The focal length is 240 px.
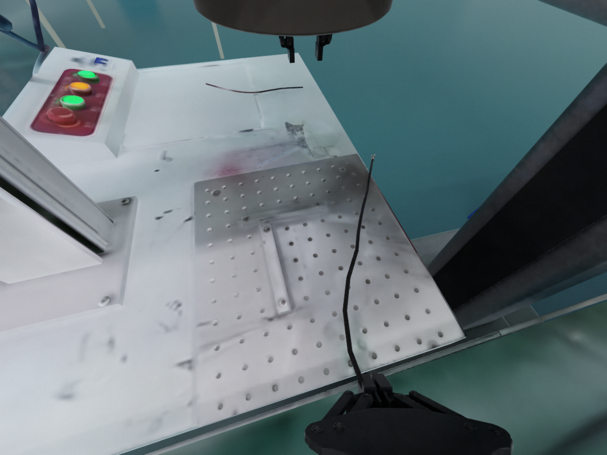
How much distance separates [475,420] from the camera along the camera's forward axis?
4.33 inches

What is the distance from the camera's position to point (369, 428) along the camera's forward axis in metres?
0.106

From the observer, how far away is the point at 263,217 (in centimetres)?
33.6

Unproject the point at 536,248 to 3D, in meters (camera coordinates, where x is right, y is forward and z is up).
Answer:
(0.348, 0.349, -0.032)

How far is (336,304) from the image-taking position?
27.0cm

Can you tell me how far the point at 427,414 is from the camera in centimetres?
11.5

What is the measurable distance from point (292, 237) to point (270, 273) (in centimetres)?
6.1

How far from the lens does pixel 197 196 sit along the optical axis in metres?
0.371

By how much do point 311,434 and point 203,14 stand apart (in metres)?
0.179

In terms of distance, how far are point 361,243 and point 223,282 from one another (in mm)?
177

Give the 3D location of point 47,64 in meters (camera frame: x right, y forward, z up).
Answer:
(-0.500, 0.512, 0.319)

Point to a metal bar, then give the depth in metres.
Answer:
(270, 251), 0.304 metres

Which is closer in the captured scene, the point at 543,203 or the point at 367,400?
the point at 367,400

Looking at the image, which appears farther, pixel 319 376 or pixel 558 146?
pixel 558 146

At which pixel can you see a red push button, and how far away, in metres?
[64, 118], 0.411 metres

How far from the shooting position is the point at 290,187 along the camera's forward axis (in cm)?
37.8

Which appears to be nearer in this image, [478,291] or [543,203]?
[543,203]

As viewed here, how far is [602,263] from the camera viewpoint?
0.292 meters

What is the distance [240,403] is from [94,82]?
63.2 centimetres
